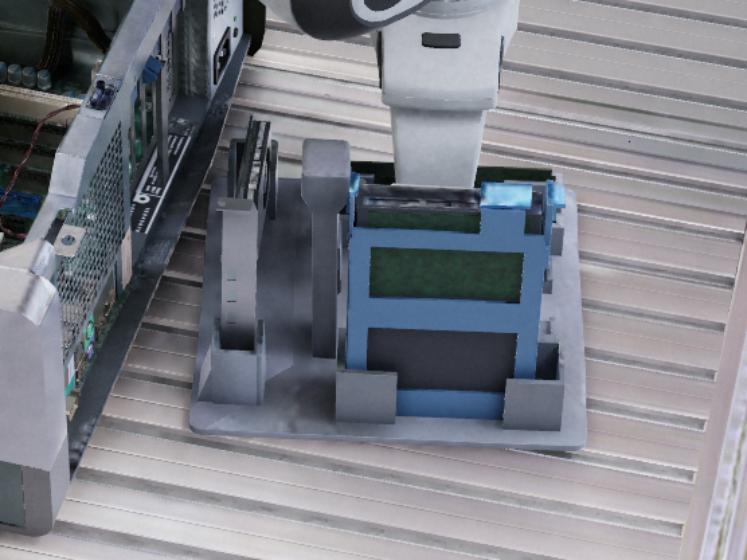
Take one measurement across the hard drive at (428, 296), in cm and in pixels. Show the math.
Real size: about 10.3 cm
Opposite edges: (348, 293), (541, 301)
Size in pixels = sqrt((541 - 348)^2 + (301 - 293)^2) = 193 px
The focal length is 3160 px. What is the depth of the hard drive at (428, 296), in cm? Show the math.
Distance = focal length * real size / size in pixels = 3160 * 10.3 / 193 = 168.6 cm
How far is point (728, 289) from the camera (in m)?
1.851
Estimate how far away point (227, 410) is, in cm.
175.6
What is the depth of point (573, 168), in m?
1.924
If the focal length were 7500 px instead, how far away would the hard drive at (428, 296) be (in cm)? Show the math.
Distance = focal length * real size / size in pixels = 7500 * 10.3 / 193 = 400.3 cm
